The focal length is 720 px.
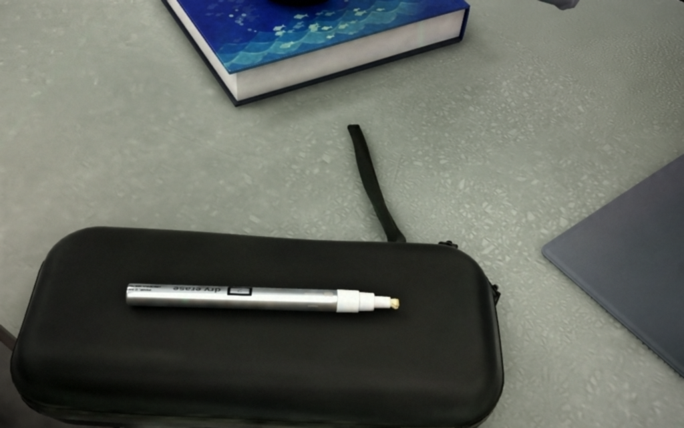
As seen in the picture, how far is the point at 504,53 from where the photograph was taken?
0.598 meters

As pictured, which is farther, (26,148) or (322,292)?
(26,148)

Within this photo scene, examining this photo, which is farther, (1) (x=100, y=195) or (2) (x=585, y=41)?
(2) (x=585, y=41)

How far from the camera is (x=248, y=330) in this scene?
0.339 m

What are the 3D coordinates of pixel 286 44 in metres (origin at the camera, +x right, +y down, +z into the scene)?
(-0.041, -0.123, 0.527)

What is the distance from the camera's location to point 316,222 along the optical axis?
45.9 cm

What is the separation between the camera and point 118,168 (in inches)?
18.81

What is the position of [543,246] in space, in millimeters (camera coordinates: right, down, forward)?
(127, 20, 457)

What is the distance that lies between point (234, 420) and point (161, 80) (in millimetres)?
298

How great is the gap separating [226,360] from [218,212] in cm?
14.9

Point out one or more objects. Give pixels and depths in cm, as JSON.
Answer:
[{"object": "silver marker pen", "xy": [214, 298], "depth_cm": 33.9}]

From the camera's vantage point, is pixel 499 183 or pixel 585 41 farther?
pixel 585 41

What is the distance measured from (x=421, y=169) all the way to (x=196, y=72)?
19.0cm

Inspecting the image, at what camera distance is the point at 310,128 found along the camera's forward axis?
1.702 feet

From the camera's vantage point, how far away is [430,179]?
1.618ft

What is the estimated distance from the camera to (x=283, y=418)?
0.329m

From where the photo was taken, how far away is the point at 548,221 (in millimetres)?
476

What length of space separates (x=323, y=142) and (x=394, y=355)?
21.2 centimetres
